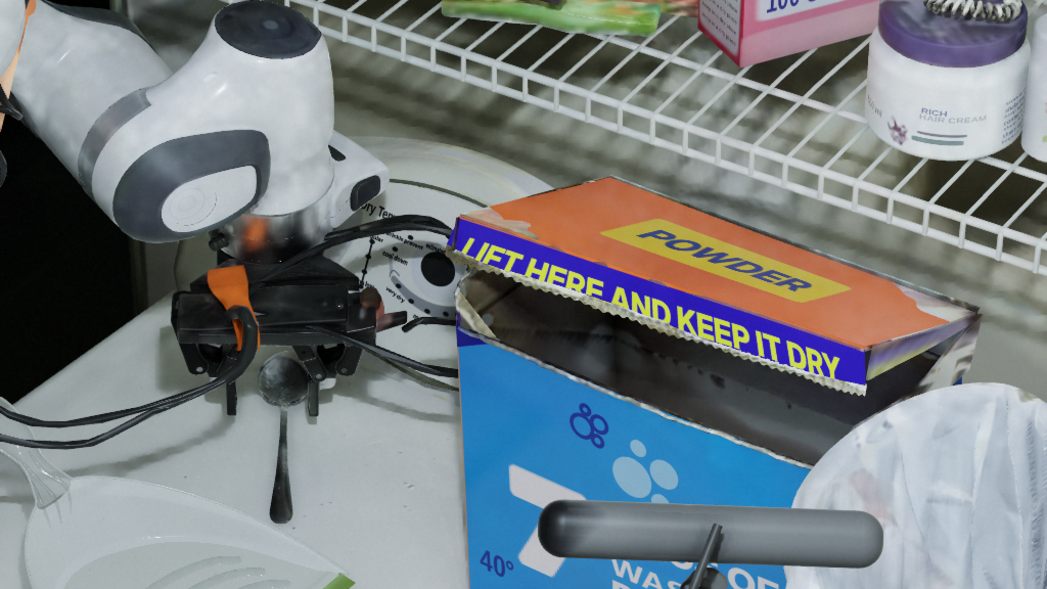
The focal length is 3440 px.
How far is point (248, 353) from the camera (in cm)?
224.9
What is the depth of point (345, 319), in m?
2.294
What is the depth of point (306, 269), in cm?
231.2
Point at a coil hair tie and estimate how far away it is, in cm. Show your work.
Location: (1003, 8)
Edge pixels: (928, 10), (1020, 10)
Apparent span = 1020 − 928 = 92 px
Actual span ≈ 5.9 cm
Depth = focal length × actual span ÷ apparent span = 3440 × 5.9 ÷ 92 = 220.6 cm
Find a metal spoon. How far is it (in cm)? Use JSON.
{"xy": [281, 367], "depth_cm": 255.5}
